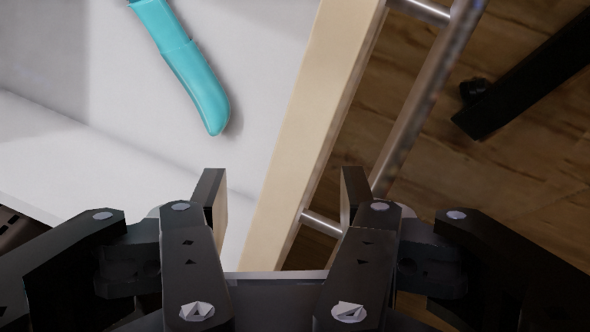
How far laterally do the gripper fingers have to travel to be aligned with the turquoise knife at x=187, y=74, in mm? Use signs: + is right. -57
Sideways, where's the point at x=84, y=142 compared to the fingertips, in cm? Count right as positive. -13.8
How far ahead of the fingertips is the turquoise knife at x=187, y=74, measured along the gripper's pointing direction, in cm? 13.0
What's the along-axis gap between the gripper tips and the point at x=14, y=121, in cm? 17.7
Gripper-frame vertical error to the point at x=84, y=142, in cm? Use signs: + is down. 3.0
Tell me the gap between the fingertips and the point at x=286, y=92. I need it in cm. 13.0
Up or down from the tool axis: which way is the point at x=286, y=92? up
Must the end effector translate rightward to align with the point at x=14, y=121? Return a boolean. false
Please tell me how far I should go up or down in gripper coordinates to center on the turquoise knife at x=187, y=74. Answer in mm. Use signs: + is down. -22
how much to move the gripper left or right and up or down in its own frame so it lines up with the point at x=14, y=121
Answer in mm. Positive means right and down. -184, 16
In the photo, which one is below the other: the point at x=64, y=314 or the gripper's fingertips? the point at x=64, y=314
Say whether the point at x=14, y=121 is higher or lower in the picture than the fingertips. higher
